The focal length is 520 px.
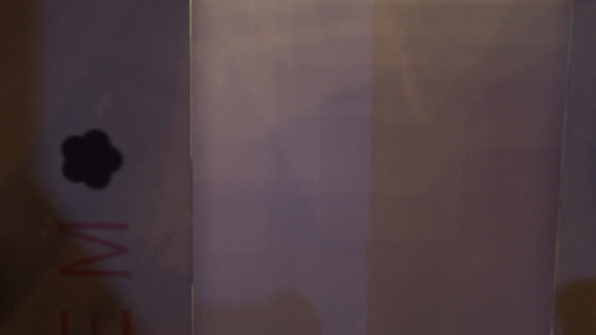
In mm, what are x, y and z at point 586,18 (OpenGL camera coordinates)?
(34, 18, -61)

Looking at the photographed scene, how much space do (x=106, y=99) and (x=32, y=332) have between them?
3.2cm

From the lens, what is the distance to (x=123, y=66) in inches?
2.50

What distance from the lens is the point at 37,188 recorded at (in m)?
0.065

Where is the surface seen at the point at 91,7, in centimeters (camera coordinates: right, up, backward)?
(-2.5, 1.9, -6.3)

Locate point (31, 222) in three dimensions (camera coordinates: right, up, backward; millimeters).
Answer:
(-34, -7, -66)

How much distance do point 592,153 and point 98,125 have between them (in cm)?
6.1

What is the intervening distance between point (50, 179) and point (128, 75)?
1.7cm

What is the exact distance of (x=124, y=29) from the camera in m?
0.063

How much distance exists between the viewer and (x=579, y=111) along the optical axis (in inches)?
2.46

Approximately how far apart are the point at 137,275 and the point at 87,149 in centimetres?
1.7

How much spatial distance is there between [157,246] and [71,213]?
12 mm

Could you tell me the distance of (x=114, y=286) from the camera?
2.61 inches

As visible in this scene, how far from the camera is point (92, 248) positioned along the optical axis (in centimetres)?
6.6

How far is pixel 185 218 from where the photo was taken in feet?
0.214

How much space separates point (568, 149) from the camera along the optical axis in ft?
0.206

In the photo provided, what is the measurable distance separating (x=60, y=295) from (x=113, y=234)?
1.1 centimetres

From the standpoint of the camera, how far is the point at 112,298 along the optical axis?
66 mm
